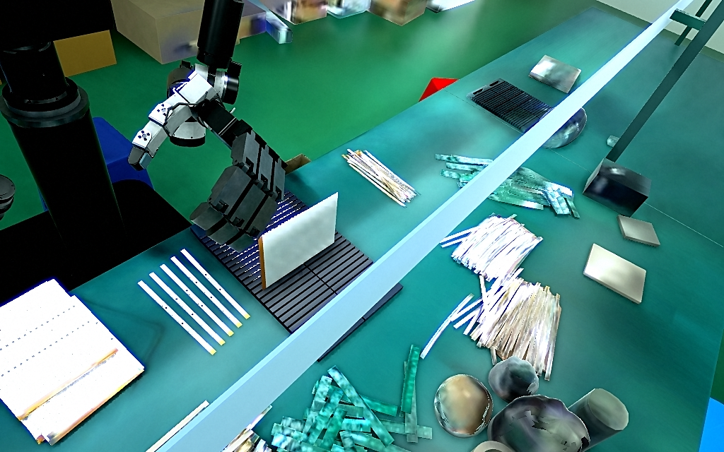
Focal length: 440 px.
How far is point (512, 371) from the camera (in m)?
0.886
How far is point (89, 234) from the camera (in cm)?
116.0
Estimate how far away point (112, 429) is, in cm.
75.0
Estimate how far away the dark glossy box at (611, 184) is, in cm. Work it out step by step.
Actual span ≈ 18.4 cm
Edges: (591, 174), (644, 201)
Apparent span = sqrt((644 - 591)^2 + (201 - 174)^2) = 59 px
Distance = focal length * actual span / apparent span = 440 * 18.4 / 59 = 137.2 cm
